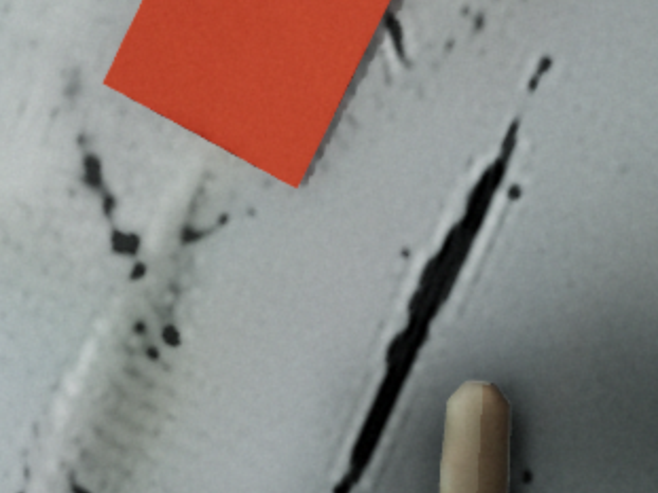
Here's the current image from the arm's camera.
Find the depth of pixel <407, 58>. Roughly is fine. 22 cm
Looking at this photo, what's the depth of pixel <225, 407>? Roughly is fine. 23 cm
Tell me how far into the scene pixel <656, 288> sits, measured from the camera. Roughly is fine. 21 cm
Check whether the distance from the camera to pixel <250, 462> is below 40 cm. yes
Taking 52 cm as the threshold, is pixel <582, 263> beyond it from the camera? no
